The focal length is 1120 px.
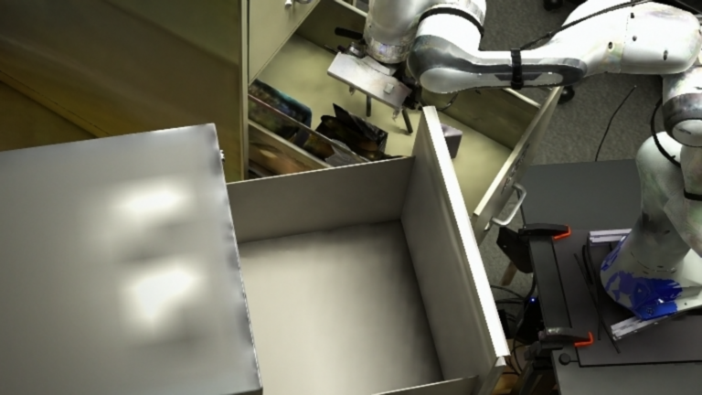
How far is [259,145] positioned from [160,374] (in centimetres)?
75.2

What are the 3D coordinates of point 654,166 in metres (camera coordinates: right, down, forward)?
(0.537, -0.054, 1.975)

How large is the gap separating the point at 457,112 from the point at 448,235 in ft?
2.170

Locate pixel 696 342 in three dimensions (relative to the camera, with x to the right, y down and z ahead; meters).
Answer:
(0.694, 0.291, 2.241)

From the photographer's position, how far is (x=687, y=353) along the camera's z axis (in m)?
2.227

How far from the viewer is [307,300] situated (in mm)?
1711

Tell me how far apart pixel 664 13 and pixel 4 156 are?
3.101 ft

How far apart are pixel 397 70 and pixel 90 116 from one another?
699 millimetres

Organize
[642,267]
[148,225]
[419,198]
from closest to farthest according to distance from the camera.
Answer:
1. [148,225]
2. [419,198]
3. [642,267]

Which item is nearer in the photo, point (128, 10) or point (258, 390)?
point (258, 390)

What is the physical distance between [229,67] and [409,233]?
15.24 inches

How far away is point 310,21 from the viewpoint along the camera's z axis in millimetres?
2180

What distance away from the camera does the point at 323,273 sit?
1736mm

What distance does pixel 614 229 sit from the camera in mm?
2362

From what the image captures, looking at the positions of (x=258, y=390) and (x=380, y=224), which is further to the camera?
(x=380, y=224)

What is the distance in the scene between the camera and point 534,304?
2944 millimetres

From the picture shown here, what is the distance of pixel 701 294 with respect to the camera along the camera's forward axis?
225.4 centimetres

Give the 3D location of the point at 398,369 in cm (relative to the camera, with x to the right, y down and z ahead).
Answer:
(7.1, 25.7, 166.4)

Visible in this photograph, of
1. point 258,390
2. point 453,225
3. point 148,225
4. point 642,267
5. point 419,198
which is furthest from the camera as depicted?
point 642,267

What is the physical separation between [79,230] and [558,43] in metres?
0.735

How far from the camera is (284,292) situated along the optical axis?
171.5cm

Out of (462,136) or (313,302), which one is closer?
(313,302)

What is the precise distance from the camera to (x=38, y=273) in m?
1.350
